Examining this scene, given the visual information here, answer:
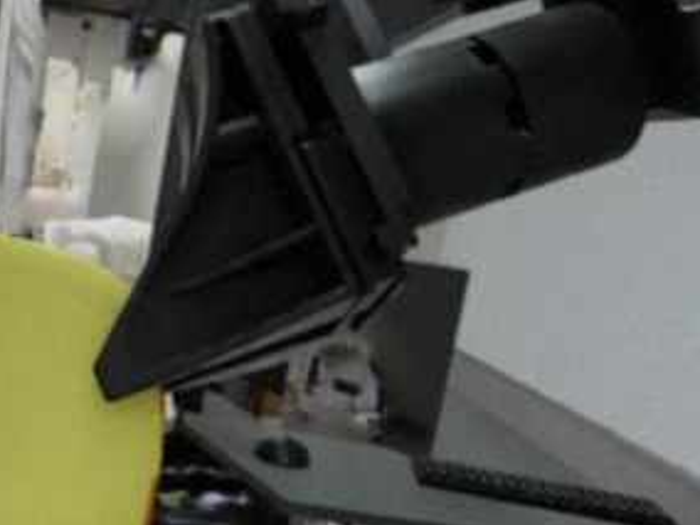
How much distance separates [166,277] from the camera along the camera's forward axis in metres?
0.344

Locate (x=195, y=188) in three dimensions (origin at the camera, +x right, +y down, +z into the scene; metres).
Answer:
(-0.046, -0.022, 0.347)

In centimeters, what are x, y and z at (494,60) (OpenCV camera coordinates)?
(4.6, -6.5, 39.2)

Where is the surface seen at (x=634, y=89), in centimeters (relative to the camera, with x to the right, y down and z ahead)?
(9.3, -5.6, 40.1)

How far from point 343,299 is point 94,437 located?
83mm

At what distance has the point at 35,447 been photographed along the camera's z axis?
319mm

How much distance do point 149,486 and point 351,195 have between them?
0.346ft

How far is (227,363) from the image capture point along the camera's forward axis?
35.8 centimetres

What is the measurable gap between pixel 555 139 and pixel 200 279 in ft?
0.423

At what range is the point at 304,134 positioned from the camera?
1.160 feet

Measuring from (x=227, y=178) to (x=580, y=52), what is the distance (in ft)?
0.408

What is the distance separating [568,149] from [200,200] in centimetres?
12.5

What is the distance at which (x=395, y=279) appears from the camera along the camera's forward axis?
0.352 metres

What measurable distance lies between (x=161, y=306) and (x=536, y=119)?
13.6 cm

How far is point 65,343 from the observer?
33.3 centimetres

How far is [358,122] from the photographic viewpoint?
351mm

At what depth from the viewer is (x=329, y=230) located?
1.127 feet

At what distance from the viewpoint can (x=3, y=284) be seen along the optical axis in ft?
1.096
